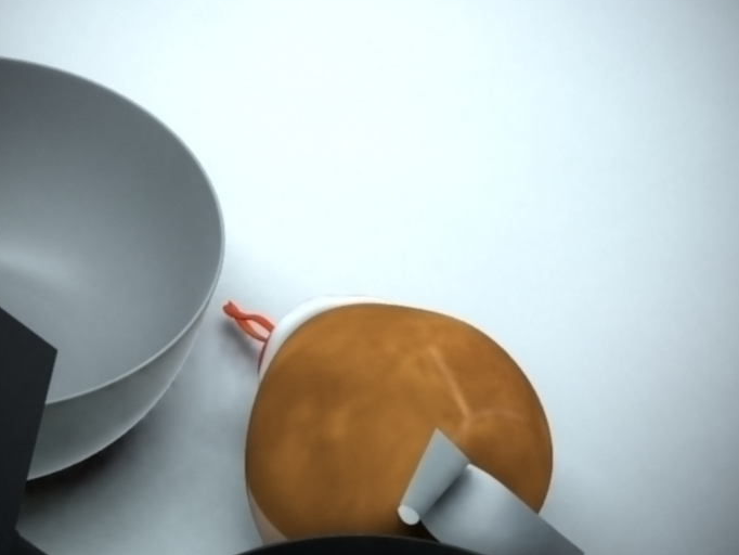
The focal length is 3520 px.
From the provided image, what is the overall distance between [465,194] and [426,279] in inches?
1.93

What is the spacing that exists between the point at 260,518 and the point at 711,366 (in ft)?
0.669

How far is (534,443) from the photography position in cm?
110.3

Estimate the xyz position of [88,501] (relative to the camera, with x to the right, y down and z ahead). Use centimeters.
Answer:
(-9.3, 7.4, 115.7)

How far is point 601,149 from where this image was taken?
1.314 metres

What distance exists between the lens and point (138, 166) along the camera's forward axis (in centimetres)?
120.4

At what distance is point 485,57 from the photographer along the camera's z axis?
1345mm

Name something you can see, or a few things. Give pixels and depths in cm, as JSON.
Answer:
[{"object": "round orange-brown toy", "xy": [376, 403], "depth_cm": 108.2}]

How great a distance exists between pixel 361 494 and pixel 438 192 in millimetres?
236

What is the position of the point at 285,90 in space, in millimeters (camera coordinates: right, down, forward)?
(-31, -70, 1318)

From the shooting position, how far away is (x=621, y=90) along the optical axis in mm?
1339

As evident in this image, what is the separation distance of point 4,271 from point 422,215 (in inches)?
6.18

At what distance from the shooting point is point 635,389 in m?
1.223

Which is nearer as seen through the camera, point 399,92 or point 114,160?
point 114,160

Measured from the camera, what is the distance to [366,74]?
133.0cm

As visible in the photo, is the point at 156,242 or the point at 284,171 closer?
the point at 156,242

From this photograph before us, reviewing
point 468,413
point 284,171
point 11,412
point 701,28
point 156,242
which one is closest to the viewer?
point 11,412

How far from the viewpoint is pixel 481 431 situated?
1087mm
